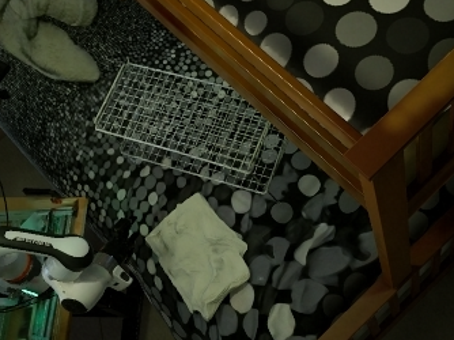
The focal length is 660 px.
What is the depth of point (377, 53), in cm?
136.4
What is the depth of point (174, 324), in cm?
235.8
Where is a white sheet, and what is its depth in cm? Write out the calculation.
Pixel: (199, 244)
Opposite edges: (171, 282), (230, 228)
Apparent span = √((230 - 171)² + (282 - 228)²) = 80 px
True span ≈ 27.3 cm
Depth = focal length × true span / apparent span = 660 × 27.3 / 80 = 225.2 cm
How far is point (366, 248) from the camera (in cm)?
207.4
